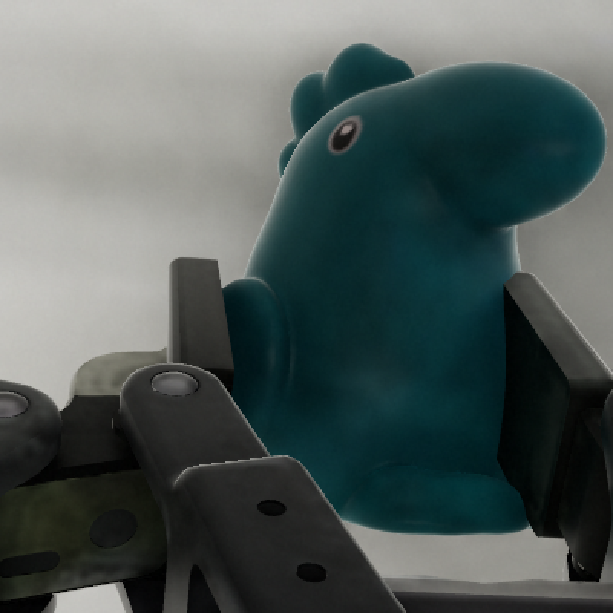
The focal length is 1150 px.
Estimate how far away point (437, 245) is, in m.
0.154
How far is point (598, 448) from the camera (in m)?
0.128
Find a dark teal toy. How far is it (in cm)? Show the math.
Location: (348, 331)
Endpoints: (355, 524), (444, 66)
Span in pixels = √((444 − 355)² + (524 − 66)²) = 467 px
Real span ≈ 6.3 cm
Distance from the camera = focal length × real span ÷ span in pixels = 1150 × 6.3 ÷ 467 = 15.5 cm
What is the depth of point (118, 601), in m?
0.260
